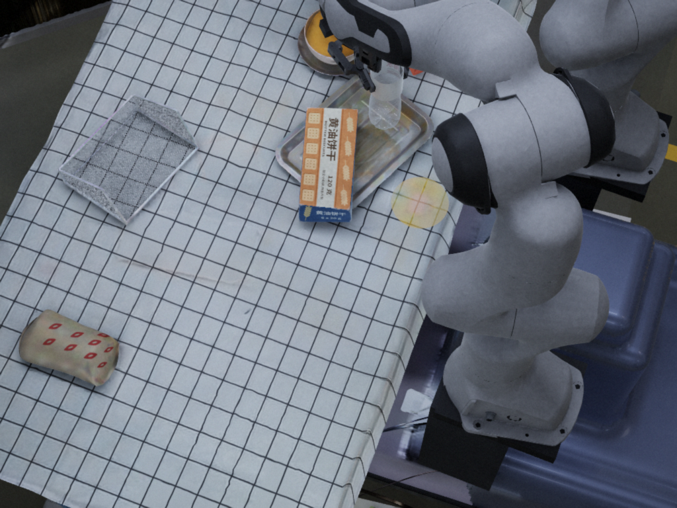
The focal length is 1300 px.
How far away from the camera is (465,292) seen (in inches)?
67.75

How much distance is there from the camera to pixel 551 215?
151.1 cm

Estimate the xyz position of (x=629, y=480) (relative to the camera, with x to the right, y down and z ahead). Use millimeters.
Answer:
(537, 418, 2399)

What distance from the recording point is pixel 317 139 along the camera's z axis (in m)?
2.227

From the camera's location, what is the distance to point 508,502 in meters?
2.485

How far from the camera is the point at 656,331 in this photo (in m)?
2.219

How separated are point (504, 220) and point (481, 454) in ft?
2.522

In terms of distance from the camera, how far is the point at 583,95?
59.04 inches

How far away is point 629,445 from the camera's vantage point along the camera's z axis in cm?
243.7

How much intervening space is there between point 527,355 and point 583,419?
26.17 inches

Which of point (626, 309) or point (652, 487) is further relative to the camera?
point (652, 487)

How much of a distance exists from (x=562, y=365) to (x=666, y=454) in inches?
20.35

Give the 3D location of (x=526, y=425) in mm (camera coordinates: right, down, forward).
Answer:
(296, 270, 2047)

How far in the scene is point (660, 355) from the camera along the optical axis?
2513mm

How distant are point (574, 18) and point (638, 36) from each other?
10.7 centimetres

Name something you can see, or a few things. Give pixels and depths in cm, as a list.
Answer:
- beige wrapped food (43, 337): 209.8 cm
- wire mesh basket (94, 186): 216.0 cm

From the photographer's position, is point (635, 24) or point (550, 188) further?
point (635, 24)

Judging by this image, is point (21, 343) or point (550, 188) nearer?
point (550, 188)
